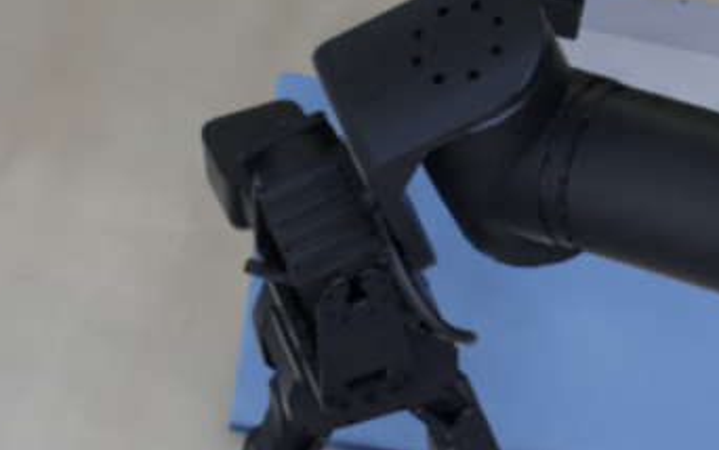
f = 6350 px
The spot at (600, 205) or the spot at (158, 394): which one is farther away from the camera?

spot at (158, 394)

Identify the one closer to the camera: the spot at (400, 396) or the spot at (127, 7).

spot at (400, 396)

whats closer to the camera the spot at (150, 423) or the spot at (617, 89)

spot at (617, 89)

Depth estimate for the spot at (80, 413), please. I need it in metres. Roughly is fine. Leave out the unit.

3.1

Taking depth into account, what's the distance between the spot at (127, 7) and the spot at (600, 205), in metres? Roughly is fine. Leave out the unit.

0.8

